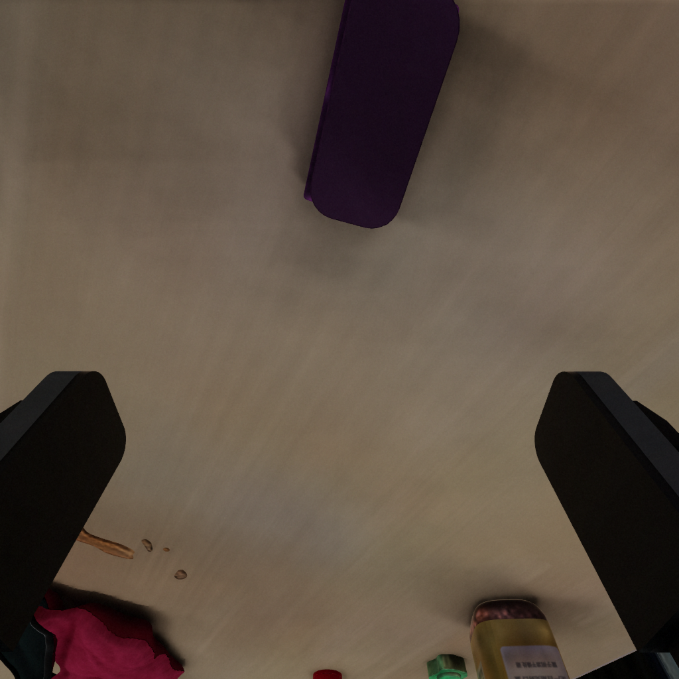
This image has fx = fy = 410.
Is the brown strip at 115,547 in front of the surface at 668,122, as seen from the camera?
Options: No | Yes
No
What is the range offset of the surface at 404,620 behind the surface at 667,162?
Options: 114 mm | 343 mm | 197 mm | 65 mm
197 mm
how far away is the surface at 536,404 from the camera in this shot
Options: 71 mm | 124 mm | 41 mm | 215 mm
215 mm
From where this photo was taken, how far away is the surface at 414,528?
Options: 130 mm | 275 mm
275 mm
